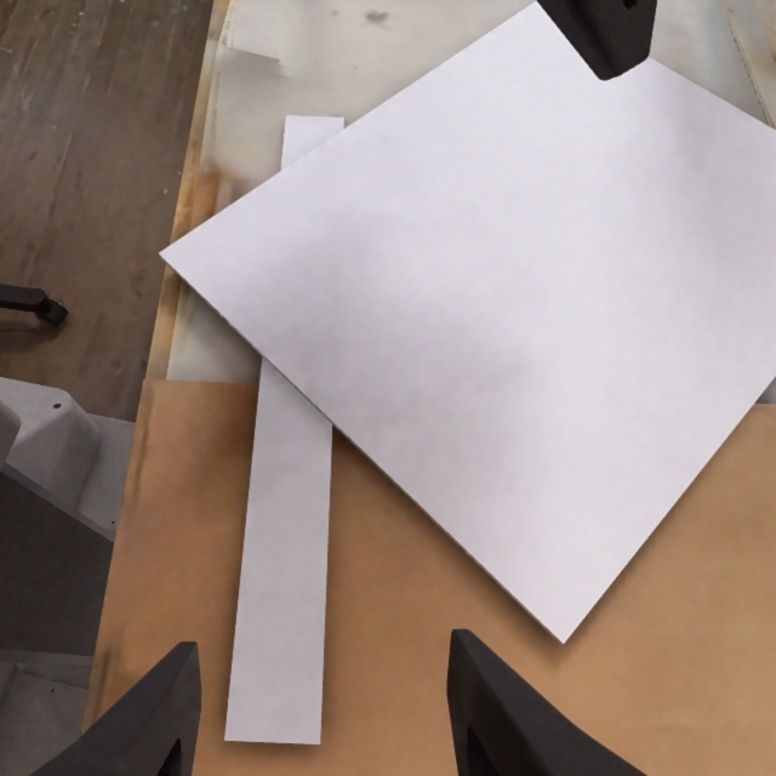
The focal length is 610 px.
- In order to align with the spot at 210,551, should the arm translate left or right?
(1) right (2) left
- 2
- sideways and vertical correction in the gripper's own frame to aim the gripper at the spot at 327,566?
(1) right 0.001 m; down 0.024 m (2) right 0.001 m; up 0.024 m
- 1
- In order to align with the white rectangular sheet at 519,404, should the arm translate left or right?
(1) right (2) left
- 1
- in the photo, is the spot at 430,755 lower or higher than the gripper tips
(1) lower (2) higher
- 1
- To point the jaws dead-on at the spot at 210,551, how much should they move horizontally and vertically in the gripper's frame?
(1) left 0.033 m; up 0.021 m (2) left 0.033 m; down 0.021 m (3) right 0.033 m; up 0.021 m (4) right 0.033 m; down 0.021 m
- 2
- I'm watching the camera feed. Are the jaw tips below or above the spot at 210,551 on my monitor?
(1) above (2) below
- 2
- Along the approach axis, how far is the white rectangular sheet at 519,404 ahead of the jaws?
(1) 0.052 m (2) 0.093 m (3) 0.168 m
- 2
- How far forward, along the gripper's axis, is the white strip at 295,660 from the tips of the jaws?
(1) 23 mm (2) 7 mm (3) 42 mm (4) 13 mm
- 3
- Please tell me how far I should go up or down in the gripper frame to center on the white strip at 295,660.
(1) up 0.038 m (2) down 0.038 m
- 2
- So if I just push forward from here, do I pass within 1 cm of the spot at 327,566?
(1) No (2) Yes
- 1
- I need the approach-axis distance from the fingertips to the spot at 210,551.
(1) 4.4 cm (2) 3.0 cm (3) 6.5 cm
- 3
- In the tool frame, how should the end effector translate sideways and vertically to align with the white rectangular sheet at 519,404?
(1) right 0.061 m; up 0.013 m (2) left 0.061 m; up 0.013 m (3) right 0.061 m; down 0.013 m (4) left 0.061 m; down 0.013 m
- 1
